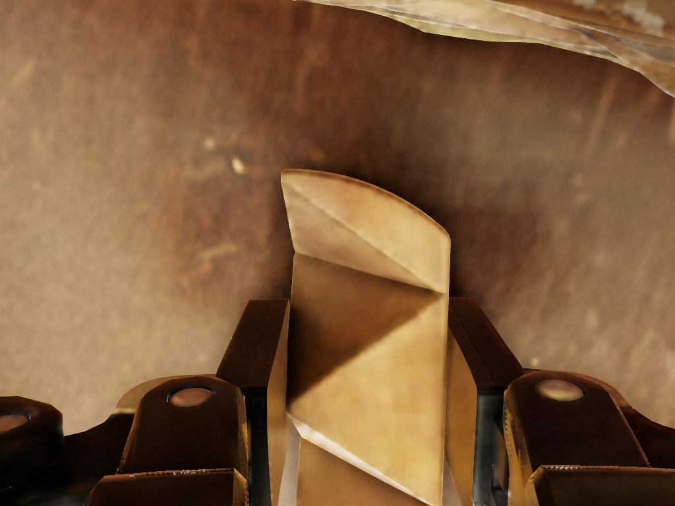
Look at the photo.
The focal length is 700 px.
| depth to pixel (x=426, y=375) (cm) | 10 |
| range to pixel (x=12, y=224) (cm) | 12 |
| distance between pixel (x=327, y=204) and pixel (x=132, y=170) (cm) | 4 |
| closest between pixel (x=467, y=3) and pixel (x=132, y=170) | pixel (x=467, y=3) |
| depth of pixel (x=184, y=228) (cm) | 12 |
| pixel (x=639, y=214) or pixel (x=327, y=204) in front | pixel (x=327, y=204) |
